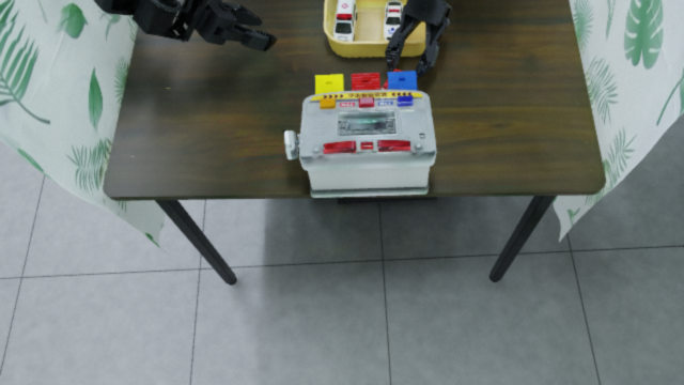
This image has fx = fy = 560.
Measured side to side, is the grey toy garage at pixel (337, 124) larger than 4in? True or false?
true
